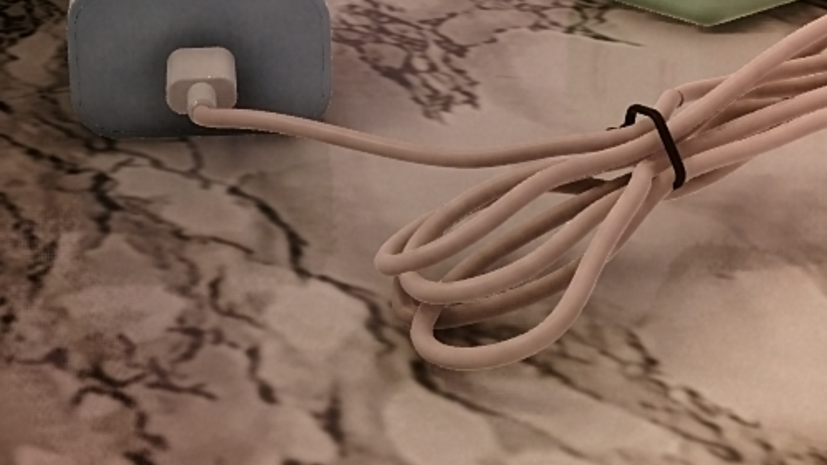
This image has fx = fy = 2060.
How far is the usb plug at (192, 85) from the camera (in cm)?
32.8
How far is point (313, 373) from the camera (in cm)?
26.5
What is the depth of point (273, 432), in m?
0.25
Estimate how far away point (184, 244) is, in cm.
30.2
